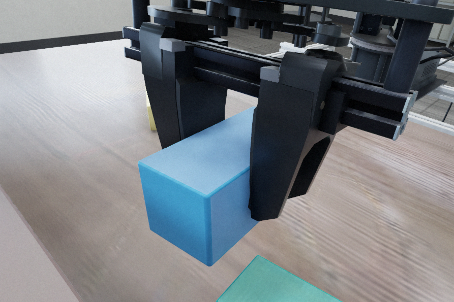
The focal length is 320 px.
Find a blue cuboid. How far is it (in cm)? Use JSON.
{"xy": [213, 158], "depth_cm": 9.8}
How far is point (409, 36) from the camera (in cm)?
6.7
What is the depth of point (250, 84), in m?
0.09
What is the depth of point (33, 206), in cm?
23.7
